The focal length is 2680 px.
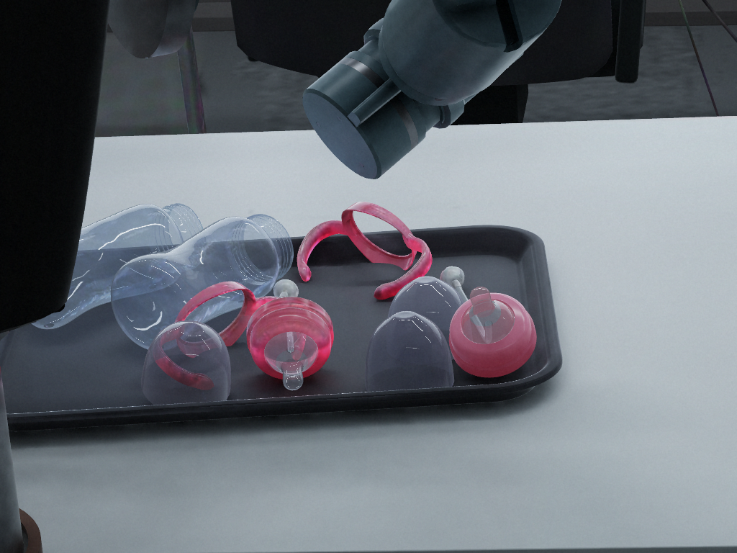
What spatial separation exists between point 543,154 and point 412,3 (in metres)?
0.689

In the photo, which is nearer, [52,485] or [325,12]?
[52,485]

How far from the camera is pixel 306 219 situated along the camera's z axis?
214.6 cm

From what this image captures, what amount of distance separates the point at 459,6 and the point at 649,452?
0.340 m

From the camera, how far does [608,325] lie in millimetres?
1900

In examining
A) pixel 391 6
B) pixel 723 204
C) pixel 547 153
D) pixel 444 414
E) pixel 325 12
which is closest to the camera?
pixel 391 6

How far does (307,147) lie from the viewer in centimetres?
231.4

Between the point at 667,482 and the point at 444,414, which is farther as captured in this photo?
the point at 444,414

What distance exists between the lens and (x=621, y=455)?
5.584ft

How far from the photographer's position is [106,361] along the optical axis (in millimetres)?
1894

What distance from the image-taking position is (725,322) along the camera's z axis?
6.204 feet

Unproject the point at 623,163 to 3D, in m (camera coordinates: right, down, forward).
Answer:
(0.211, -0.094, 2.219)

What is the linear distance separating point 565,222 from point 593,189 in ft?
0.257

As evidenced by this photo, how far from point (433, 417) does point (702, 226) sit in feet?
1.274

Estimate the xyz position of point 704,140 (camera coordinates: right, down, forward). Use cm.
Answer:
(28.3, -11.4, 225.7)

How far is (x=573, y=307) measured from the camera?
6.353ft

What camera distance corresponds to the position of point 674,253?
6.633 feet
